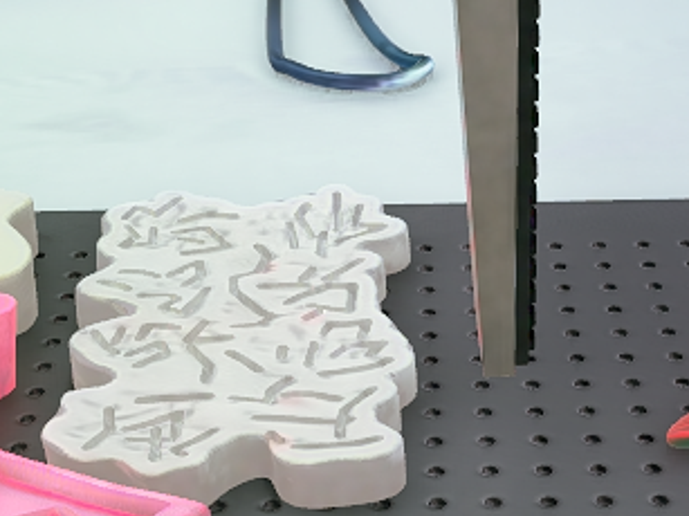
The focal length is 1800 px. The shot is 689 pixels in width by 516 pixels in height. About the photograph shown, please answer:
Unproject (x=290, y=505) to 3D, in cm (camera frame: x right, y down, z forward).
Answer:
(-1.3, 5.8, 42.6)

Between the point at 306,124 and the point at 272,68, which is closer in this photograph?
the point at 306,124

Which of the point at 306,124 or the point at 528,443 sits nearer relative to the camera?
the point at 528,443

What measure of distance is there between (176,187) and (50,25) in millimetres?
169

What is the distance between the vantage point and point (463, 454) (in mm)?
443

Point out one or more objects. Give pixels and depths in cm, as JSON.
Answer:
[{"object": "white text mould", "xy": [295, 315], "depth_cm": 48.2}]

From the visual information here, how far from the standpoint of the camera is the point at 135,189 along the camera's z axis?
590mm

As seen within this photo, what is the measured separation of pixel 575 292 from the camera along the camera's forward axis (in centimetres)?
51.3

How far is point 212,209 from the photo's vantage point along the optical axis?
54.2cm

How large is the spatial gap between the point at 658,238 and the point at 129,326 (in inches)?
6.51

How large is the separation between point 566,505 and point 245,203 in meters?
0.193

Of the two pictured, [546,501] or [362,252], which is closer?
[546,501]

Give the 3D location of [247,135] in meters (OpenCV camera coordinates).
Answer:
(-0.034, -0.043, 0.626)

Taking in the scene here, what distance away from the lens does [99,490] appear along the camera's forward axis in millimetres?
406

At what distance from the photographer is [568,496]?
42.6 cm

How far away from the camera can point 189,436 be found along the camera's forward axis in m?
0.434

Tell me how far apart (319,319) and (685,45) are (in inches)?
10.54

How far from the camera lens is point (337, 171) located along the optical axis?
598mm
